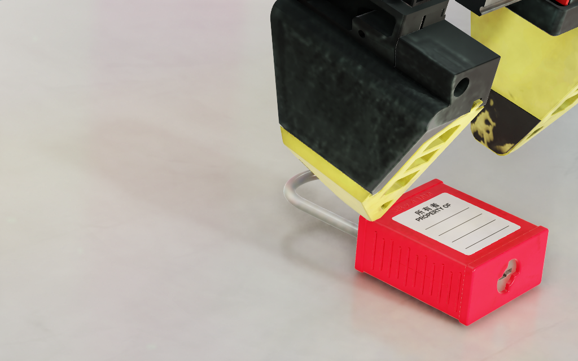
Which is nearer to the camera, would you say: the spot at pixel (305, 93) or the spot at pixel (259, 180)? Answer in JSON. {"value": "spot at pixel (305, 93)"}
Which sits in front relative to the camera, the spot at pixel (157, 50) or the spot at pixel (92, 342)? Answer in JSON. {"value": "spot at pixel (92, 342)"}
Where along the depth axis is the red padlock at (433, 228), counting from the camera (cm)? Answer in JSON. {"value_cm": 50.5}
the depth at the spot at pixel (533, 119) (cm)? Answer in JSON. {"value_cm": 51.9}
Is the separation between the spot at pixel (93, 276) and the camera under 23 centimetres? Answer in JSON. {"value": false}
How far off is the spot at pixel (275, 261) from whoever took this picture (cm)? Answer in JSON. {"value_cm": 52.2}
how far apart the spot at pixel (93, 276) and the red padlock at (433, 228)
Measure in cm. Answer in JSON. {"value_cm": 10.5}
